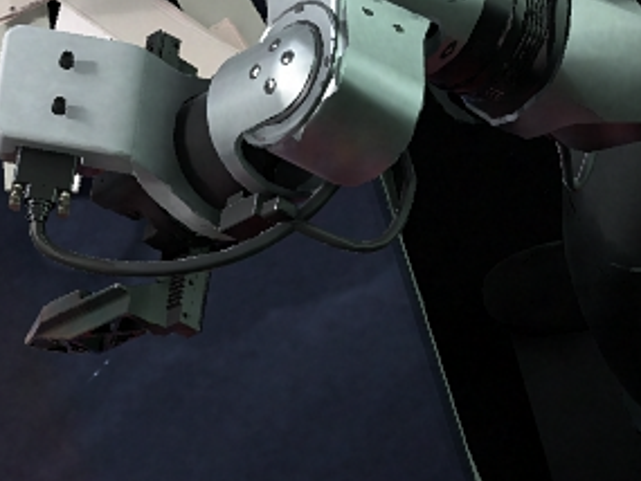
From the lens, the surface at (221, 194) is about 1.13 m away.
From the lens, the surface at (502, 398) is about 2.21 m away.
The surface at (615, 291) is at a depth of 1.62 m.
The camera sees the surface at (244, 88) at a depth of 1.10 m.
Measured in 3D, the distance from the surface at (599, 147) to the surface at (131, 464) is 0.30 m.
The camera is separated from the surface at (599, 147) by 1.22 m.
